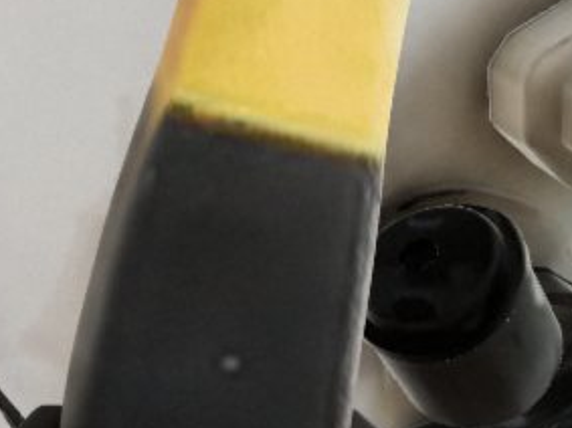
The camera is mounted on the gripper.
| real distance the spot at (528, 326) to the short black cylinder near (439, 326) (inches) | 0.6 |
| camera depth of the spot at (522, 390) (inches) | 5.4 |
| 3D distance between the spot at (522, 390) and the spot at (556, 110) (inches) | 1.9 |
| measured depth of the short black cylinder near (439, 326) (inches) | 5.1 |
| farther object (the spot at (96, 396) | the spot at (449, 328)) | spot at (449, 328) |
